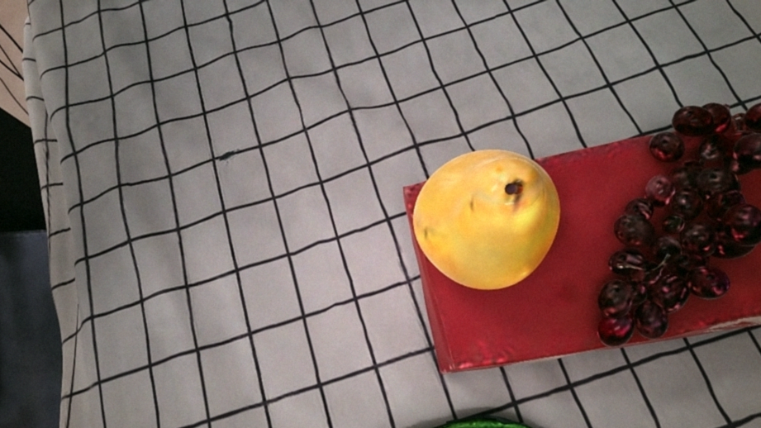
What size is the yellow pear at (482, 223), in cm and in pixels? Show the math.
Physical span ≈ 7.2 cm
Opposite edges: (450, 278), (523, 155)
Span in pixels = sqrt((523 - 450)^2 + (278 - 155)^2) = 143 px
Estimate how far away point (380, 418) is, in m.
0.32
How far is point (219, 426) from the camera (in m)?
0.32
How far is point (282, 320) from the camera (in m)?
0.34
